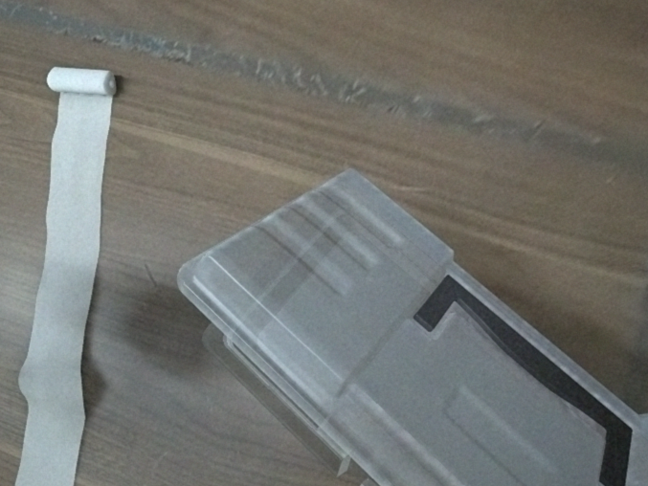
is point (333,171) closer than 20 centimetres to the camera no
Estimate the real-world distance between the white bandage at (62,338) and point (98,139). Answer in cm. ~17 centimetres
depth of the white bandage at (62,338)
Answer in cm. ~39 centimetres
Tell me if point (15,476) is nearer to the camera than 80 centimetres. yes
